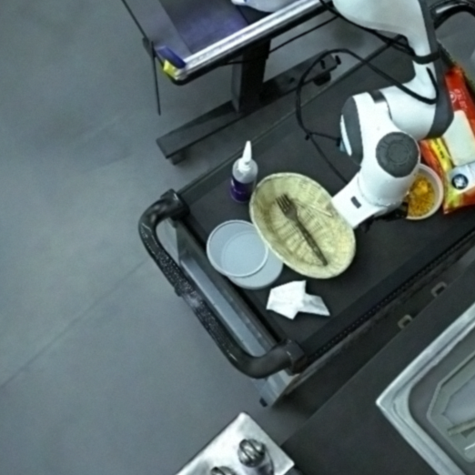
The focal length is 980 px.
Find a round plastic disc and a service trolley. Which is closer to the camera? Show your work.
Round plastic disc: pixel (250, 256), depth ≈ 190.4 cm
Service trolley: pixel (263, 345), depth ≈ 222.3 cm
Comparison: 190.4 < 222.3
Answer: round plastic disc
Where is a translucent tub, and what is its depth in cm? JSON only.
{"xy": [472, 448], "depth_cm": 193.8}
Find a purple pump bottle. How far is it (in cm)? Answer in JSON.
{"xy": [243, 181], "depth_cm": 181.7}
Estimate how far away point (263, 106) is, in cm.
279.5
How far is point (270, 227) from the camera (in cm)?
193.4
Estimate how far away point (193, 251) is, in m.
2.27
